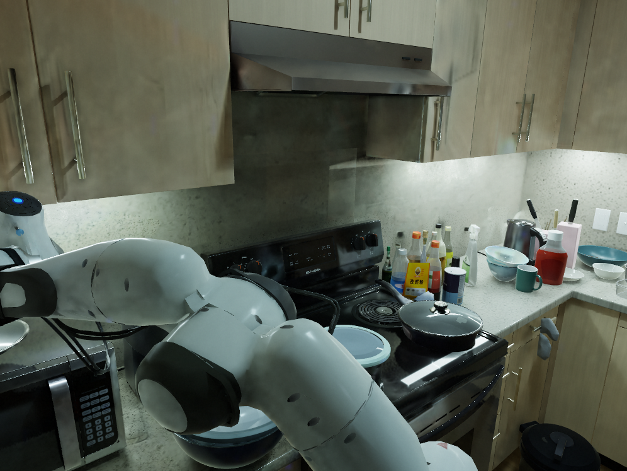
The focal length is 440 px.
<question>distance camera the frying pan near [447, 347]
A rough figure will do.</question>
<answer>about 4 ft</answer>
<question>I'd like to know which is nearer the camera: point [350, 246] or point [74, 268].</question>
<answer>point [74, 268]</answer>
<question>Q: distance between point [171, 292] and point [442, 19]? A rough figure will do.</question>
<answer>about 5 ft</answer>
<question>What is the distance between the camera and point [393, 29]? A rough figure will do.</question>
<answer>about 4 ft</answer>
